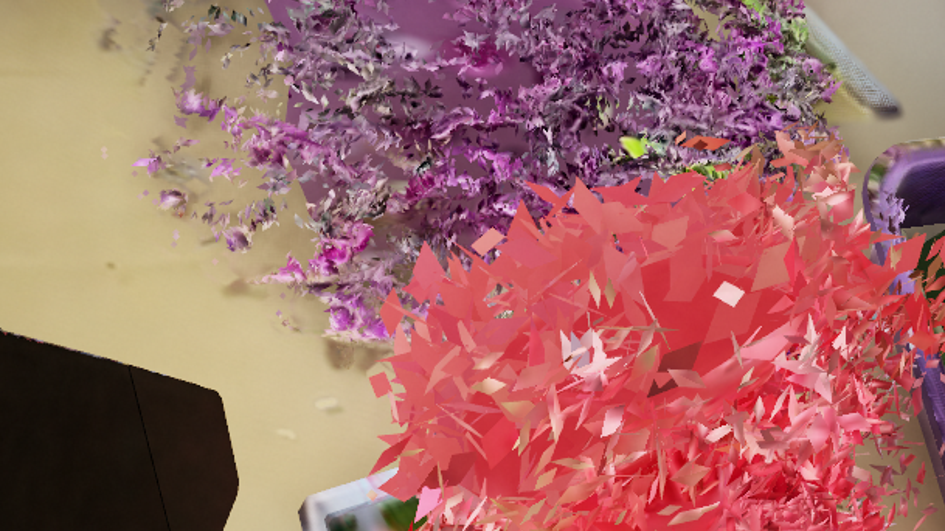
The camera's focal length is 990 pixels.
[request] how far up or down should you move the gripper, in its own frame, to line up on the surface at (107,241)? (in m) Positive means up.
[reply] -0.091
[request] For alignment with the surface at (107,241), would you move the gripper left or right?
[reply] left
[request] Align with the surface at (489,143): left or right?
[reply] left
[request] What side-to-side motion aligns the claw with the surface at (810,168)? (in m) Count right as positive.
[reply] +0.023
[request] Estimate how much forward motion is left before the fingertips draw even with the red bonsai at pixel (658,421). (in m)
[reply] 0.007
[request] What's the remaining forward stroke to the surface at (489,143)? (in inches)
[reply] 8.7
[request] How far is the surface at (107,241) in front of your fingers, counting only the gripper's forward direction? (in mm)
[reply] 204
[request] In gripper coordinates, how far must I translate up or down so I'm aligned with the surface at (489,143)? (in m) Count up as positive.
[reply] -0.064
